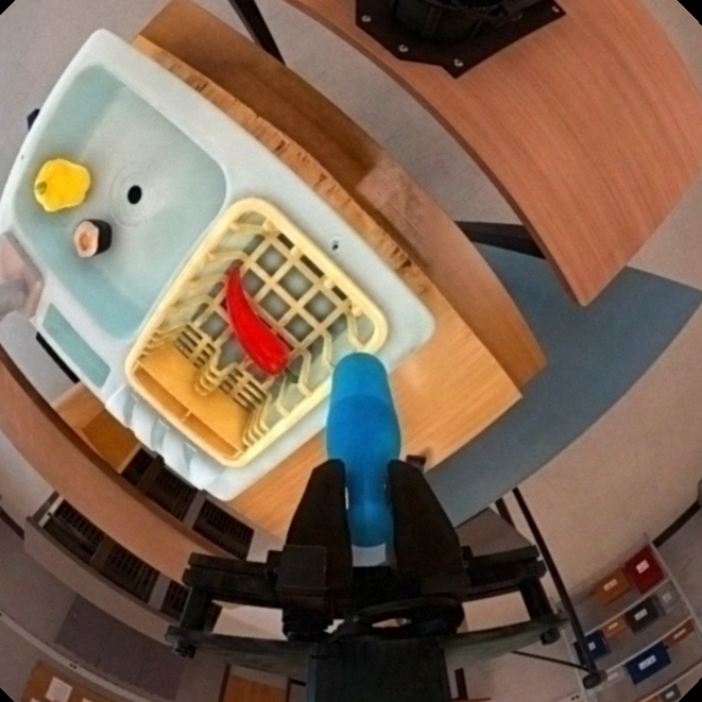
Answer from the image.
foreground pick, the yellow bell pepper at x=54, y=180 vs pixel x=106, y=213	yellow bell pepper at x=54, y=180
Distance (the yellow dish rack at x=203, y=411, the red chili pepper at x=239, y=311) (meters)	0.085
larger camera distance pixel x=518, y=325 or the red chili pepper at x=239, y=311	pixel x=518, y=325
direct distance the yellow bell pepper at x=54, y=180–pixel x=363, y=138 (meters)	0.280
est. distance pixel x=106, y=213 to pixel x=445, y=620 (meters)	0.367
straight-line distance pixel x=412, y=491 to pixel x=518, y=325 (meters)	0.282
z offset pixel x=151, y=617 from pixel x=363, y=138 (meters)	0.506
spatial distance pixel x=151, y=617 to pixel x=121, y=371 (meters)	1.185
